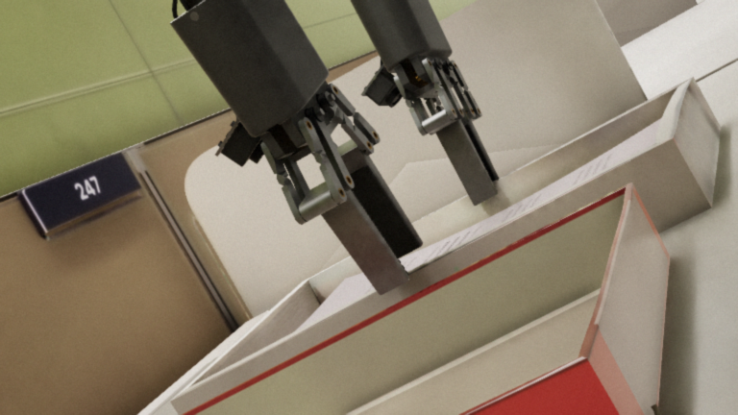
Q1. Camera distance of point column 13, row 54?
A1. about 1.48m

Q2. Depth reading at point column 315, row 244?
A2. about 1.48m

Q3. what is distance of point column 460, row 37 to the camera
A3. about 1.38m

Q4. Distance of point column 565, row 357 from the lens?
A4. about 0.56m

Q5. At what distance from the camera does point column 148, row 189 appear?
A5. about 1.53m

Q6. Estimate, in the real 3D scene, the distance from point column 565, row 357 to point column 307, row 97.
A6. about 0.24m

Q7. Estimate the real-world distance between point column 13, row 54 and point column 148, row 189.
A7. about 0.23m

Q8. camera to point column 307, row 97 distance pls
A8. about 0.72m

